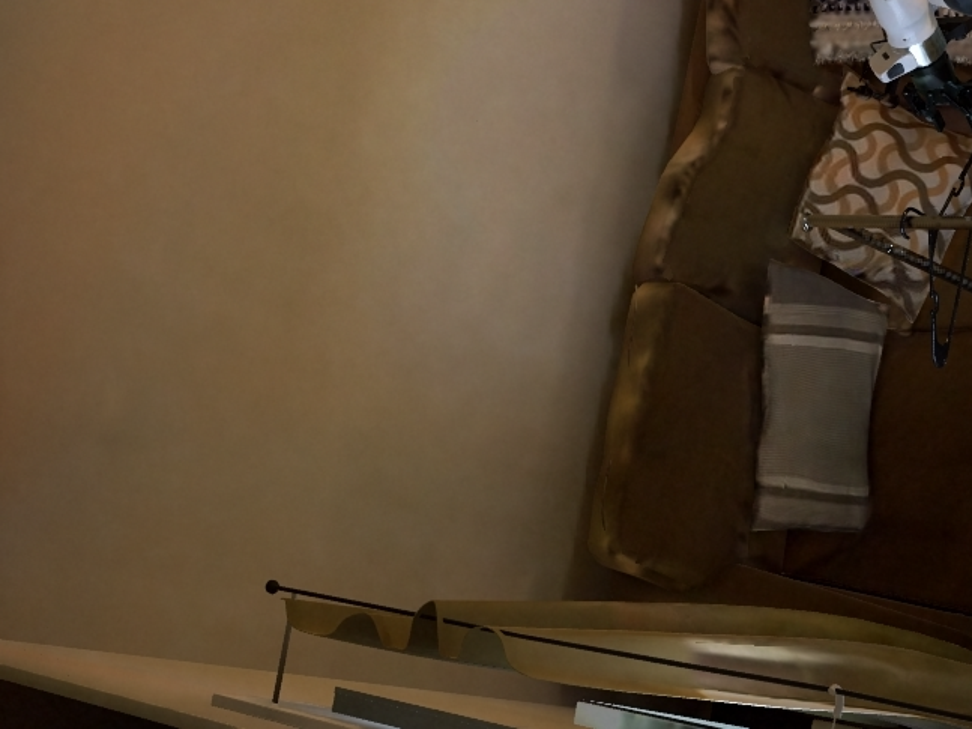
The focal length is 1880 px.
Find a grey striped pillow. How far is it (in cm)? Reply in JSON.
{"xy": [831, 329], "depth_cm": 442.8}
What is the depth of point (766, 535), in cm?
444.5
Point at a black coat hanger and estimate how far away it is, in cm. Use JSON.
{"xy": [938, 349], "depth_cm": 326.1}
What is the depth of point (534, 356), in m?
4.598
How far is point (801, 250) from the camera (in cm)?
461.5
